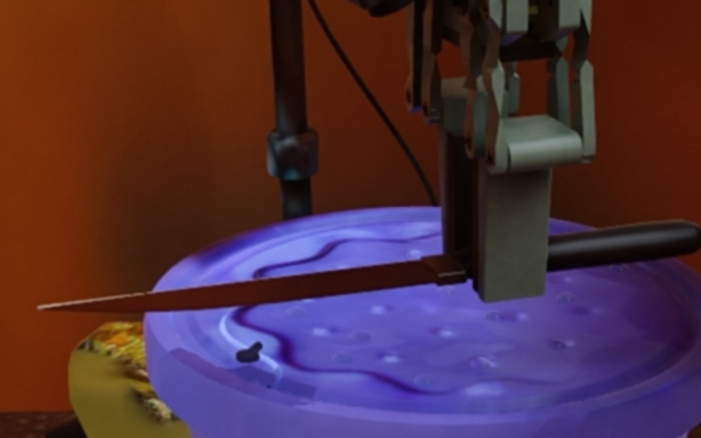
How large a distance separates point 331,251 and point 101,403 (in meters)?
0.200

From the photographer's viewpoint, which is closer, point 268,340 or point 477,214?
point 477,214

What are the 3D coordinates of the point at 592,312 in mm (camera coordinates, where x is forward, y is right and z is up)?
(581, 95, -37)

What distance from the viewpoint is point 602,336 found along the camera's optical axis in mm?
558

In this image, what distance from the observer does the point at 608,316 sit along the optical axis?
577 millimetres

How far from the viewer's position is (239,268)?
62.5 cm

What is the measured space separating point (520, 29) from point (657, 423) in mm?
154

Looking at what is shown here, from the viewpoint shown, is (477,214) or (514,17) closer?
(514,17)

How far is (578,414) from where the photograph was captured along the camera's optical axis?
495mm

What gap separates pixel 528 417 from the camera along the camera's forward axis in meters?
0.491

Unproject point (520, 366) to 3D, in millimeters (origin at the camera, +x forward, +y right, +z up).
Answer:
(532, 61, -53)

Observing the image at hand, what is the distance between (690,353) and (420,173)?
1.133 ft

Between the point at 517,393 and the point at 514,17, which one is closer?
the point at 514,17

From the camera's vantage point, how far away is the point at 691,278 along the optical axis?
2.008 feet

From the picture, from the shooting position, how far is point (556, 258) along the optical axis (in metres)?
0.514

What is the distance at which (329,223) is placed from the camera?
0.685m

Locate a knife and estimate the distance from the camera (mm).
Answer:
(379,275), 505 mm

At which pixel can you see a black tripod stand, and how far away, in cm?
(297, 156), 78.2 cm

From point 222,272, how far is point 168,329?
0.064 m
